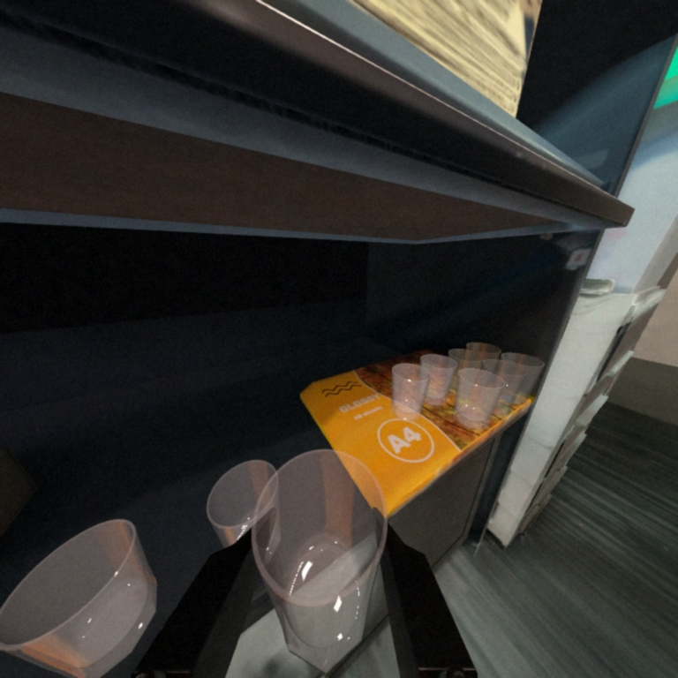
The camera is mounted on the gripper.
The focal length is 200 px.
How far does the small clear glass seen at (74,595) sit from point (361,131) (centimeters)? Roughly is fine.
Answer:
around 30 cm
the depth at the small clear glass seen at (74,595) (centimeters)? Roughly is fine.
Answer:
around 13 cm
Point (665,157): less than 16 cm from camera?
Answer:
no
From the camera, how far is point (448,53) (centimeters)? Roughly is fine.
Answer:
around 11 cm
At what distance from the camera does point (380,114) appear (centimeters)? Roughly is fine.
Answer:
around 6 cm
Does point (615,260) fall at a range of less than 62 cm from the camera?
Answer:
yes
